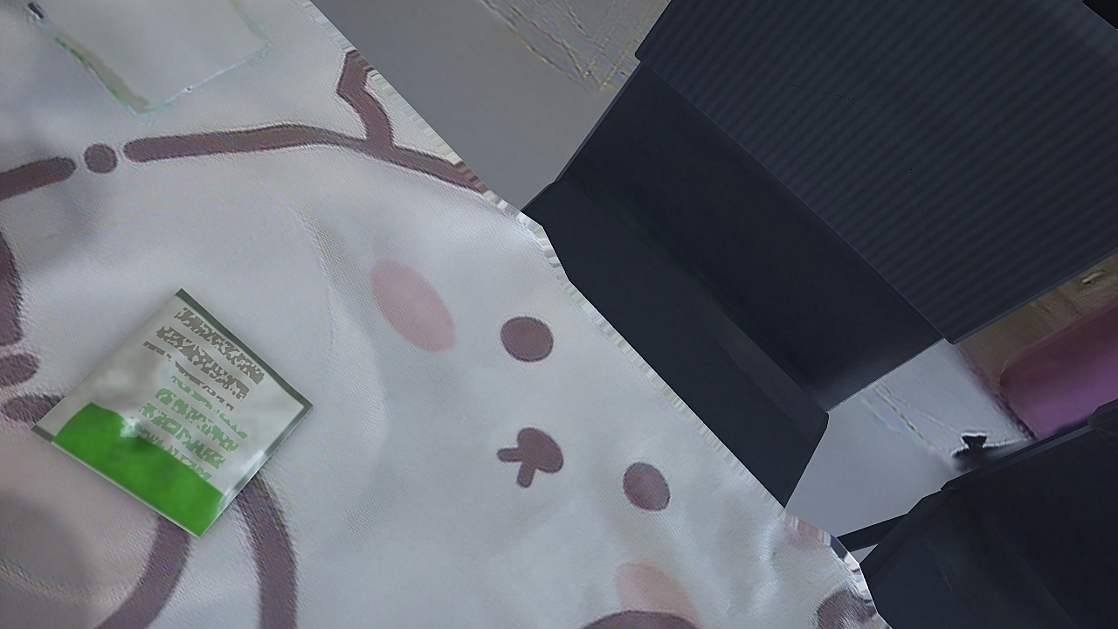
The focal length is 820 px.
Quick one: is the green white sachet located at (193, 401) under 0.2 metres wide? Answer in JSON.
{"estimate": true}
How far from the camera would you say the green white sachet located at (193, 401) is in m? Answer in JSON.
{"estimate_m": 0.30}
